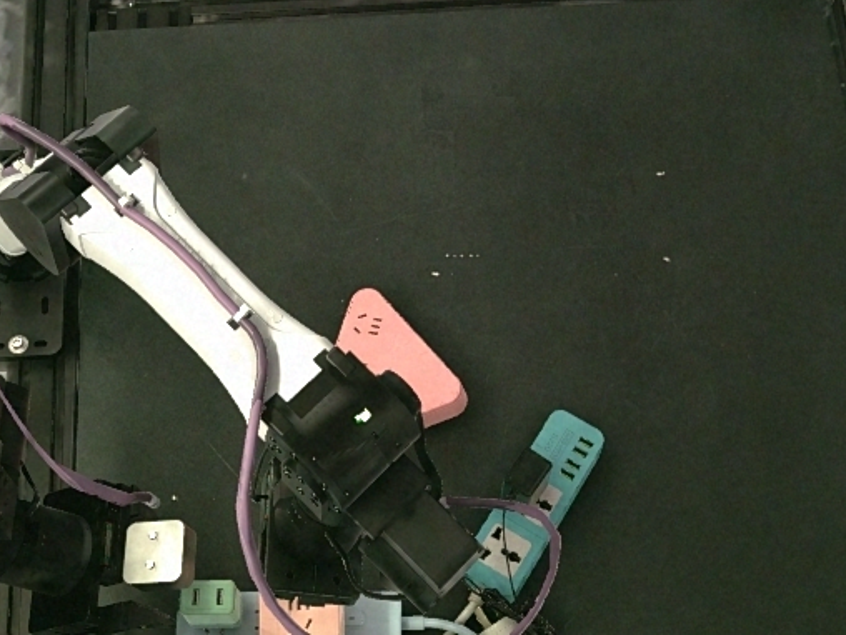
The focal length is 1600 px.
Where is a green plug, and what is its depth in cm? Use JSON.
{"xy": [204, 609], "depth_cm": 119.7}
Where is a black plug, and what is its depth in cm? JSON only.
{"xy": [530, 477], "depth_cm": 124.1}
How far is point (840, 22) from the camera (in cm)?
155.5
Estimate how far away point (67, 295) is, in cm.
138.7
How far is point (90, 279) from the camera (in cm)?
139.6
